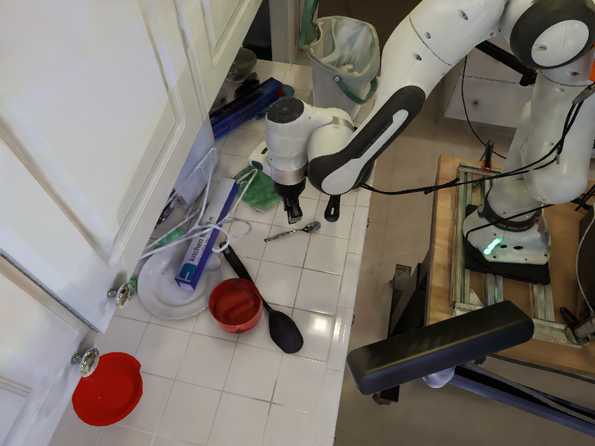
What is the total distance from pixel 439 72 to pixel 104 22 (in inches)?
19.11

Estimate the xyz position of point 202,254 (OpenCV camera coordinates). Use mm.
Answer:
(-235, 78, 1053)

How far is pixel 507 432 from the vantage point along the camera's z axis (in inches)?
67.99

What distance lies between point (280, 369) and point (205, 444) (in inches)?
8.48

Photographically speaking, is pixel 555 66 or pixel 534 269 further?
pixel 534 269

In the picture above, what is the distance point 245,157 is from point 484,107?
1.728 meters

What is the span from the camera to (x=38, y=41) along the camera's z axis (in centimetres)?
33.3

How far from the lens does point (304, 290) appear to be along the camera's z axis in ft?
3.518

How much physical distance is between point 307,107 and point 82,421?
0.809 metres

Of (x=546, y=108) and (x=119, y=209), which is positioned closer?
(x=119, y=209)

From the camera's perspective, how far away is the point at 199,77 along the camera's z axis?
65.9cm

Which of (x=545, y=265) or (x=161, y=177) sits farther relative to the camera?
(x=545, y=265)

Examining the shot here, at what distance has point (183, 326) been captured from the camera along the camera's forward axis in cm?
102.2

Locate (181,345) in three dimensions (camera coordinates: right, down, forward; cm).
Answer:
(-27.2, 28.8, 99.7)

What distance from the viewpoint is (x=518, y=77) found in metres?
2.236

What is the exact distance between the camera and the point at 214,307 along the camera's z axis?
1028 mm

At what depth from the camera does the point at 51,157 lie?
0.373 m
